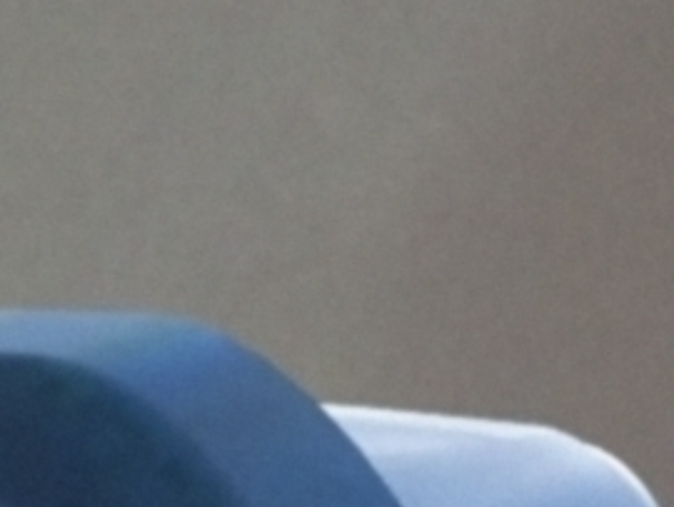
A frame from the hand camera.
(1) From the camera, how far is point 8,358 in centimetres? Reply in plain English.
Solution: Depth: 8.0 centimeters.
(2) How far is point 220,465 from where the picture was taken in centimetres? Reply in plain English.
Solution: That's 6.9 centimeters.
(3) Guess how far point 283,455 is from the lens. Report lengths in centimetres. Reply in plain English.
Solution: Depth: 7.1 centimeters.
(4) Tell me the distance from the viewpoint to point 430,438. Report lengths in centimetres. Reply in plain English.
Solution: Roughly 12.4 centimeters.
(5) Report the depth value at point 463,453. Report lengths in centimetres. Reply in plain English.
Solution: Close to 11.8 centimeters.
(6) How far back from the lens is point 96,353 in centimetres? Reply in plain English.
Solution: I'd estimate 7.7 centimeters.
(7) How much distance separates the camera from point 173,463 in centimetres? Reply in plain English.
Solution: Approximately 6.9 centimeters.
